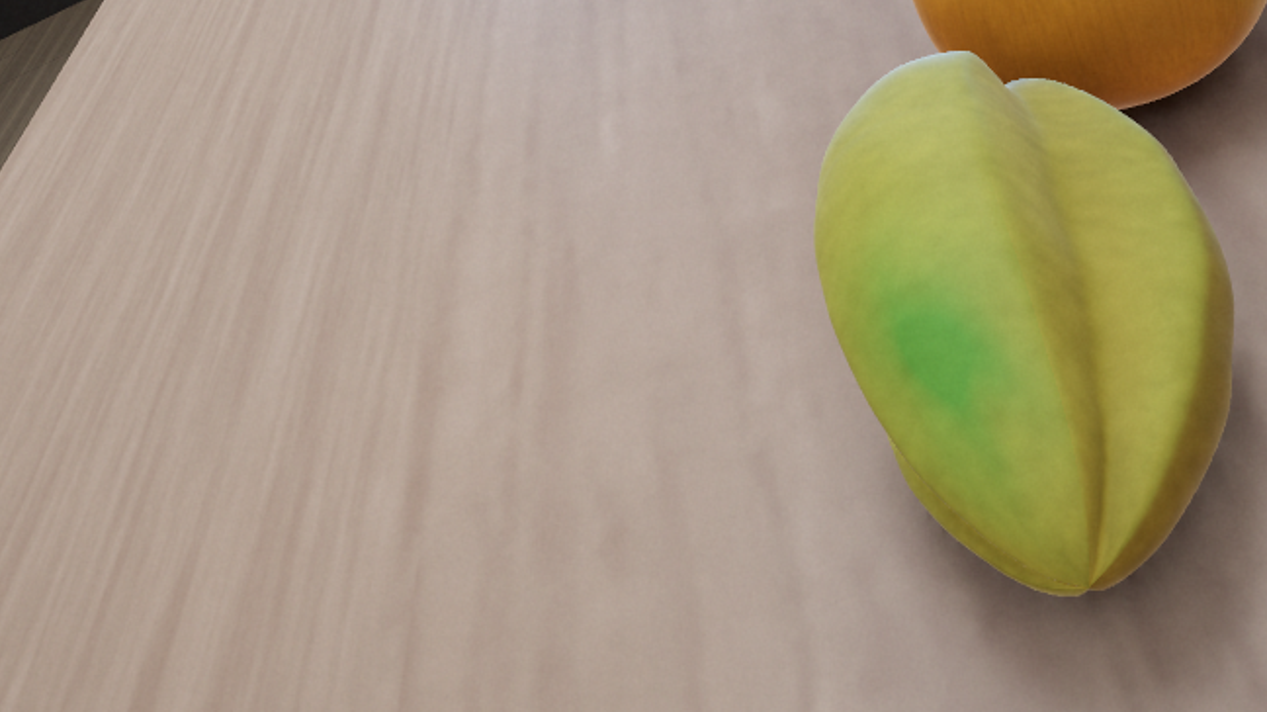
<question>Hey, how wide's the yellow green starfruit in mm?</question>
<answer>Around 57 mm across.</answer>
<question>Sanity check: how long is the yellow green starfruit really in mm?</question>
<answer>Approximately 82 mm.</answer>
<question>How far from the camera would you say the yellow green starfruit is in mm?</question>
<answer>The depth is 161 mm.</answer>
